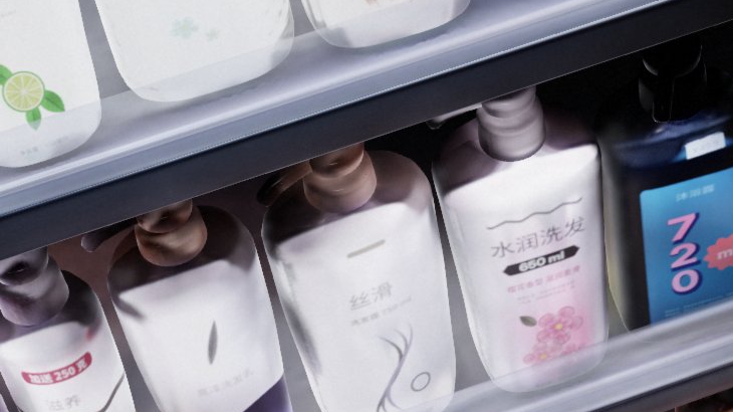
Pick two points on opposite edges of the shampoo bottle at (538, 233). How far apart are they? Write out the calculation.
True span ≈ 8.0 cm
Opposite edges: (452, 255), (604, 218)
Span in the image = sqrt((604 - 452)^2 + (255 - 218)^2) = 156 px
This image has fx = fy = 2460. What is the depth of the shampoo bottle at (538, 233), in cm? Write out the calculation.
Depth = focal length * true span / span in the image = 2460 * 8.0 / 156 = 126.2 cm
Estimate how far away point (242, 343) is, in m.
1.228
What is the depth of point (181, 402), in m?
1.246
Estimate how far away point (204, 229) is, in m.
1.185
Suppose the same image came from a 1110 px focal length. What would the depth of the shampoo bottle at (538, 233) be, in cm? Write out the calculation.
Depth = focal length * true span / span in the image = 1110 * 8.0 / 156 = 56.9 cm
